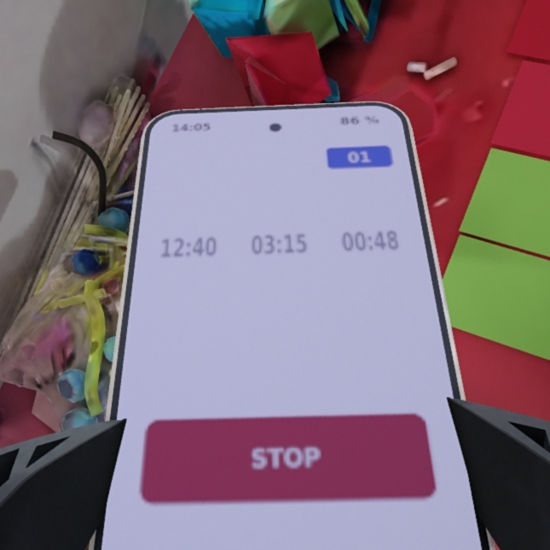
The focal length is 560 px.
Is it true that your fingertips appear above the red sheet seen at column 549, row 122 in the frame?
No.
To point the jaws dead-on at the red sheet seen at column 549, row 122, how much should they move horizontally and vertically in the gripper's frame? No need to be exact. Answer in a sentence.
The alignment correction needed for the red sheet seen at column 549, row 122 in the gripper's own frame is 22 cm to the right and 9 cm up.
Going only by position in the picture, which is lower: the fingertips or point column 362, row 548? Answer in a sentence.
In the picture, point column 362, row 548 appears lower than the fingertips.
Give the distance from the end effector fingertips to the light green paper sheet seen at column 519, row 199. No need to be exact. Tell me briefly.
Close to 41 cm.
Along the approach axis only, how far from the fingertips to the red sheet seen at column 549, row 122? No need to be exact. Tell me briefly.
About 37 cm.
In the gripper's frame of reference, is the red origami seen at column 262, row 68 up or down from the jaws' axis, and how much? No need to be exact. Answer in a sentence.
The gripper's vertical error to the red origami seen at column 262, row 68, expressed in its own frame, is 13 cm up.
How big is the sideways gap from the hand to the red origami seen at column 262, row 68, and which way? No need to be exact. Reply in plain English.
For the red origami seen at column 262, row 68: 1 cm to the left.
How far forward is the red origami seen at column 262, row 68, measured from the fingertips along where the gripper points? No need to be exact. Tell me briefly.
The red origami seen at column 262, row 68: 38 cm.
